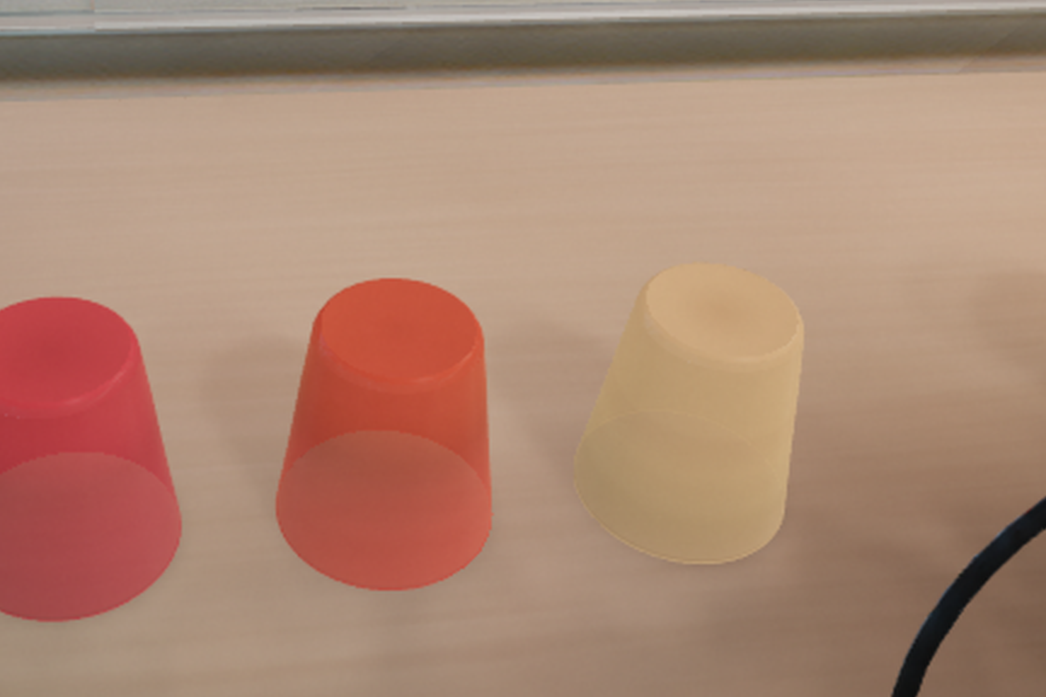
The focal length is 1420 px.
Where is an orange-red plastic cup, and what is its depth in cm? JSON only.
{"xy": [352, 492], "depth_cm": 45.8}
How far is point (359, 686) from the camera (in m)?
0.444
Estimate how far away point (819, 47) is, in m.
0.814
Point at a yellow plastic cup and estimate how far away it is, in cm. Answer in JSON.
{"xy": [722, 369], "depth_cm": 45.4}
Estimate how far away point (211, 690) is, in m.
0.440
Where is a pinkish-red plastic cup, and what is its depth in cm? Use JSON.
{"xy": [49, 444], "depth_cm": 42.4}
